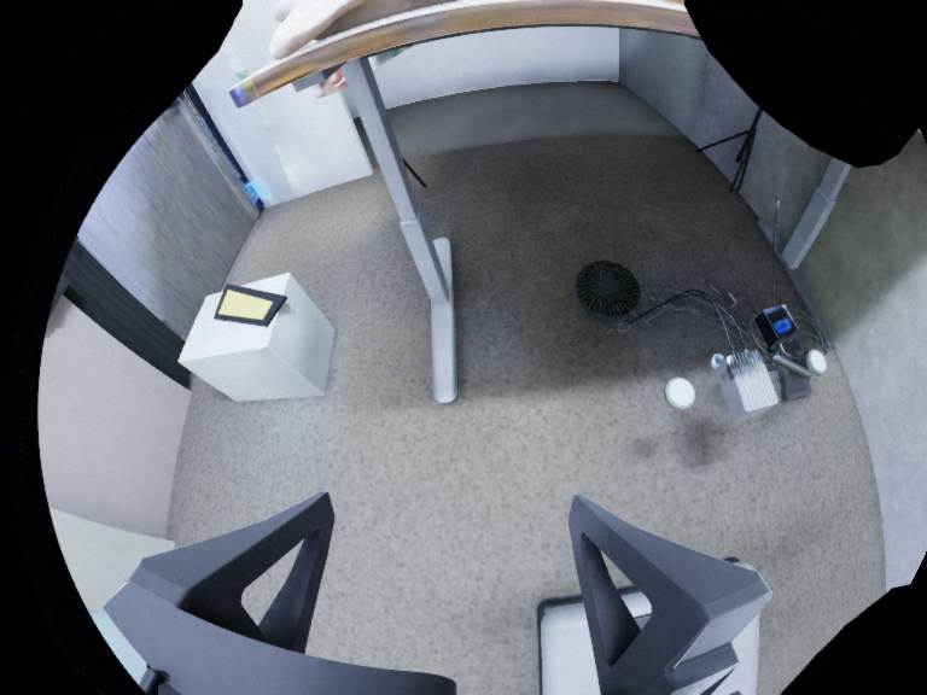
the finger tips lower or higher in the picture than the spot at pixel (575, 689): Higher
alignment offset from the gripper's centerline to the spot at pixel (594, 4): 4.5 in right / 12.5 in up
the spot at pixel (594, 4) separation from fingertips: 14.6 in
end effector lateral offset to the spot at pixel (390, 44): 2.3 in left
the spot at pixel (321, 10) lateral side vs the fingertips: Left
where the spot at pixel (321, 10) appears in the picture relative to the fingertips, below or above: Above
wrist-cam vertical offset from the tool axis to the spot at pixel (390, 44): 11.0 in up
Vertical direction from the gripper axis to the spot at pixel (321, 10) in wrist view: Up
